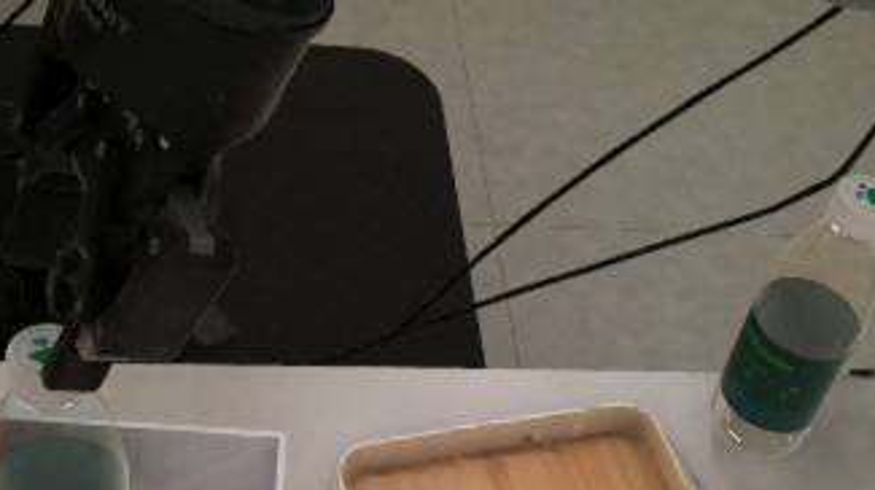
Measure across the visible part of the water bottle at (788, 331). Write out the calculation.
Physical span ≈ 6.0 cm
Endpoints: (748, 311), (847, 361)
Span in pixels = sqrt((847 - 748)^2 + (361 - 311)^2) = 111 px
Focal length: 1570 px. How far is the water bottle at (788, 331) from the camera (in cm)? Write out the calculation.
Depth = focal length * physical span / span in pixels = 1570 * 6.0 / 111 = 84.9 cm
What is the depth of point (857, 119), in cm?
202.8
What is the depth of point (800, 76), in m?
2.063
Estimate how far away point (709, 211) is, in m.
1.858
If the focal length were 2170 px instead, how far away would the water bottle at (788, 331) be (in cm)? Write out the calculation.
Depth = focal length * physical span / span in pixels = 2170 * 6.0 / 111 = 117.3 cm
